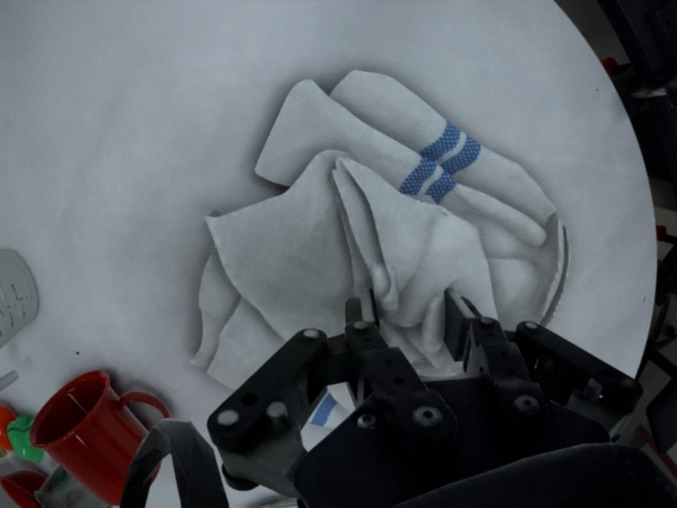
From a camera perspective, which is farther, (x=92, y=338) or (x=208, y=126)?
(x=92, y=338)

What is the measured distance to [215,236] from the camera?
0.147 meters

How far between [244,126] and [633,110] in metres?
0.275

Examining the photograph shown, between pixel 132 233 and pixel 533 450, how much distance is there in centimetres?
22.5

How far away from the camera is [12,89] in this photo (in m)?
0.150

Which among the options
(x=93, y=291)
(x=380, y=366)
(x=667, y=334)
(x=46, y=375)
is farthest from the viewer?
(x=667, y=334)

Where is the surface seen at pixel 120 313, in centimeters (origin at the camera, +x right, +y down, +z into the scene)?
(-15.5, 4.2, 20.3)

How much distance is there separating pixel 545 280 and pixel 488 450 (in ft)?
0.447

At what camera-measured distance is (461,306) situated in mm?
138

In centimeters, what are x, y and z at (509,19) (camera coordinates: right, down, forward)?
(10.2, -13.9, 14.9)

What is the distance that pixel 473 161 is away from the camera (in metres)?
0.171

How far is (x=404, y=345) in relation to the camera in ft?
0.574

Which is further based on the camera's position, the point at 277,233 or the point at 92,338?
the point at 92,338

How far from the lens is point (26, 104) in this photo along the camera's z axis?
0.508 feet

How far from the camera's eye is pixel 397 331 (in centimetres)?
17.2

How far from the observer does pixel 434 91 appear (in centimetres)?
16.4

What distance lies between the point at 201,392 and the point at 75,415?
0.436 feet
